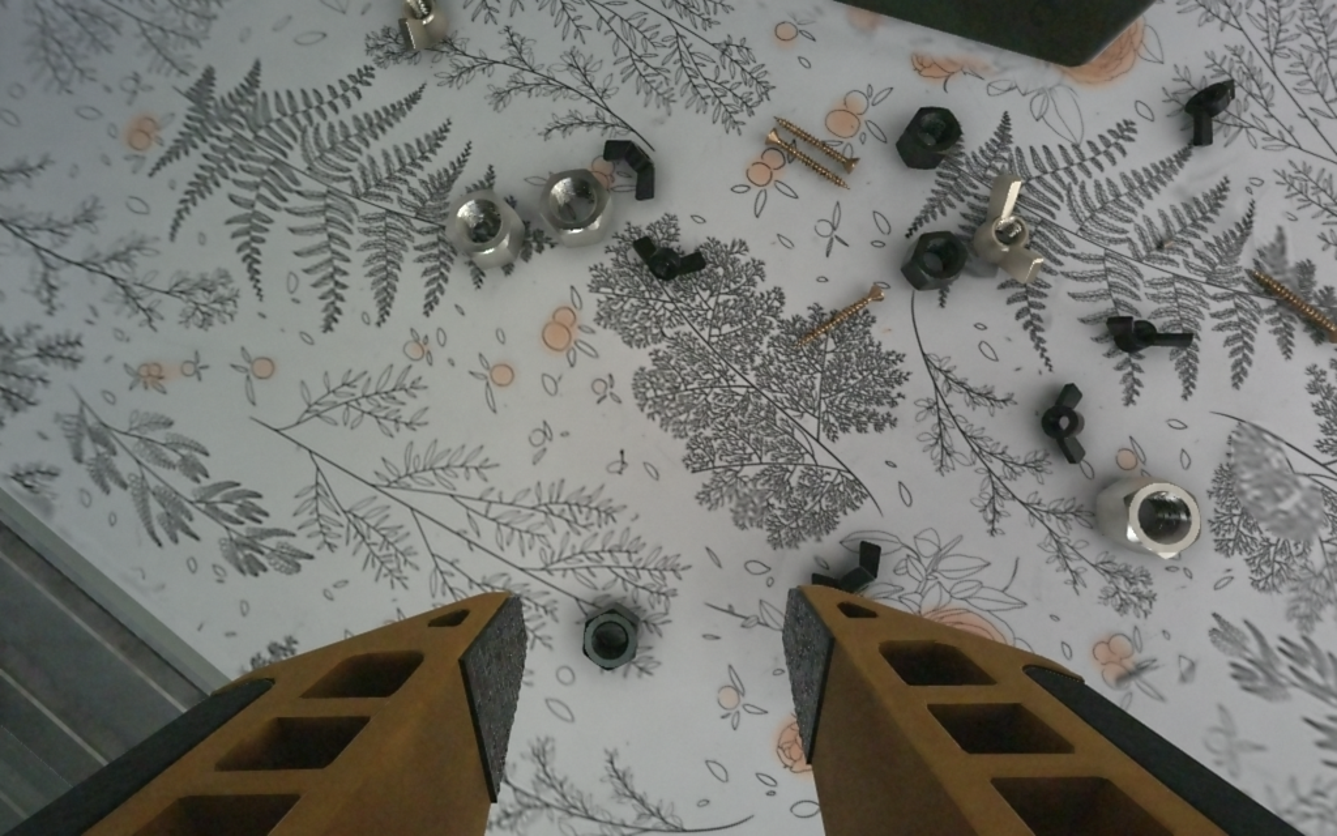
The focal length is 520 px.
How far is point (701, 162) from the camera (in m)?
0.195
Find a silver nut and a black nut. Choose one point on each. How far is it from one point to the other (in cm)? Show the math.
Silver nut: at (582, 184), depth ≈ 18.3 cm
Black nut: at (592, 627), depth ≈ 16.8 cm
Offset in the image plane ≈ 15.0 cm
Depth offset = 18.3 − 16.8 = 1.5 cm
Total distance = √(offset in the image plane² + depth offset²) = √(15.0² + 1.5²) = 15.1 cm
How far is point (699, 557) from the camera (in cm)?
18.0
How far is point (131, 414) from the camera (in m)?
0.191
